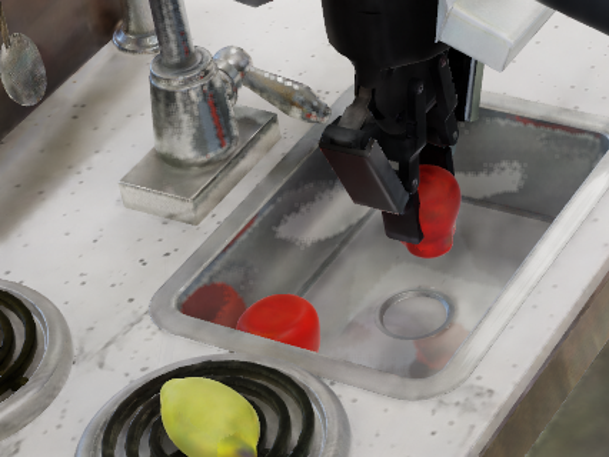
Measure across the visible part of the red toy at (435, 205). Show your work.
Actual span ≈ 5.0 cm
Edge pixels: (423, 258), (444, 170)
Apparent span = √((444 − 423)² + (258 − 170)²) = 90 px
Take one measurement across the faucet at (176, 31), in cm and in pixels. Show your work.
Actual span ≈ 1.8 cm
Edge pixels: (157, 36), (190, 28)
Apparent span = √((190 − 157)² + (36 − 28)²) = 34 px
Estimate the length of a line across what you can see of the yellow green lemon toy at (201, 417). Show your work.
Actual span ≈ 4.5 cm
Edge pixels: (161, 417), (256, 417)
Apparent span = 256 − 161 = 95 px
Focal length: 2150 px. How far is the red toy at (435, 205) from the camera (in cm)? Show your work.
Distance from the camera = focal length × actual span ÷ apparent span = 2150 × 5.0 ÷ 90 = 119.4 cm
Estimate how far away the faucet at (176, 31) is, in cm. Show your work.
Distance from the camera = focal length × actual span ÷ apparent span = 2150 × 1.8 ÷ 34 = 113.8 cm
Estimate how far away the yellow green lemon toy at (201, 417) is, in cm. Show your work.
Distance from the camera = focal length × actual span ÷ apparent span = 2150 × 4.5 ÷ 95 = 101.8 cm
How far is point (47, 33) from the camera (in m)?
1.296
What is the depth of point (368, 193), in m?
1.122
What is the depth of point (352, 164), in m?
1.098
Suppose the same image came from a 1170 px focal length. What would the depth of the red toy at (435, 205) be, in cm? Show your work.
Distance from the camera = focal length × actual span ÷ apparent span = 1170 × 5.0 ÷ 90 = 65.0 cm
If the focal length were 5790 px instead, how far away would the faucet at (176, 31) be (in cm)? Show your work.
Distance from the camera = focal length × actual span ÷ apparent span = 5790 × 1.8 ÷ 34 = 306.5 cm
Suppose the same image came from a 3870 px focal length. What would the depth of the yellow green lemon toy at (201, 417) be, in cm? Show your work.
Distance from the camera = focal length × actual span ÷ apparent span = 3870 × 4.5 ÷ 95 = 183.3 cm
